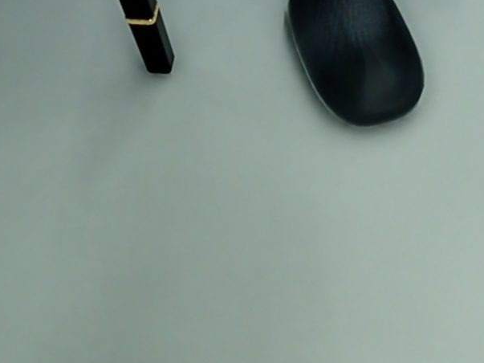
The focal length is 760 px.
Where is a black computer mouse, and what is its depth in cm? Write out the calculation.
Position in the image: (351, 78)
Edges: (303, 65), (406, 24)
Span in pixels = √((406 - 303)² + (65 - 24)²) = 111 px
True span ≈ 5.8 cm
Depth = focal length · true span / span in pixels = 760 · 5.8 / 111 = 39.7 cm
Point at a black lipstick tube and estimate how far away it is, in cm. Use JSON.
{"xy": [133, 3], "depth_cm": 35.9}
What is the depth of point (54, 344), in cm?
34.7
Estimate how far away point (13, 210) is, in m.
0.377
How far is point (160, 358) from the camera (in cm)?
34.2
